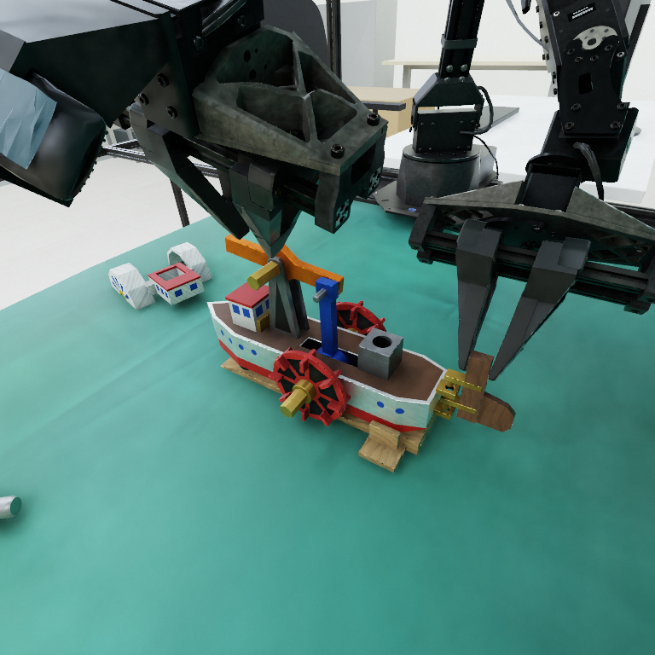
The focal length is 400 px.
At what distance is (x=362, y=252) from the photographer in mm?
592

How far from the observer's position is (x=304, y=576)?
0.803ft

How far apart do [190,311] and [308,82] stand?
345mm

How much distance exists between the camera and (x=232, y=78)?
0.165 meters

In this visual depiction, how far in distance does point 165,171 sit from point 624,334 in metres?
0.453

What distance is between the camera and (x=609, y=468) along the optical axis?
29.4 centimetres

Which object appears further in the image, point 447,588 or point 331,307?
point 331,307

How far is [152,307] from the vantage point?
0.495m

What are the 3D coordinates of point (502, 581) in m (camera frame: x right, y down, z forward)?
(0.104, 0.151, 0.238)

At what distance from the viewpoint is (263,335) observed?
354mm

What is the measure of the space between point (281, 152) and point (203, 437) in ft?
0.818

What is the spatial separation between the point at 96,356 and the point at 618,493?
0.477m

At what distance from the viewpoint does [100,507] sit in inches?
11.28

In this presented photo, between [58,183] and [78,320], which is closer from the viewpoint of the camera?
[58,183]

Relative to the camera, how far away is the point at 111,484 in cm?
30.0

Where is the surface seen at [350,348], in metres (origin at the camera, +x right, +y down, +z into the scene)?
(0.020, 0.017, 0.335)

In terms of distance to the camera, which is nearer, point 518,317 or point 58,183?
point 58,183
